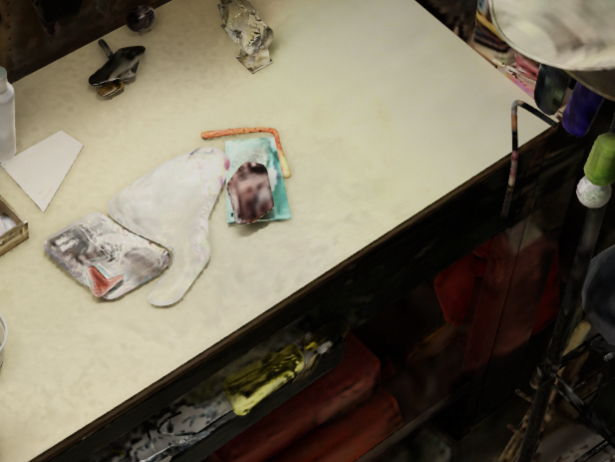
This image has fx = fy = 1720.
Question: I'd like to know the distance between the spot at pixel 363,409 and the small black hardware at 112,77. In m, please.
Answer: 0.80 m

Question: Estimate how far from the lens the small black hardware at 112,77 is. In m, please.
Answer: 2.74 m

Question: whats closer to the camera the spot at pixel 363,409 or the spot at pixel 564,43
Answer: the spot at pixel 564,43

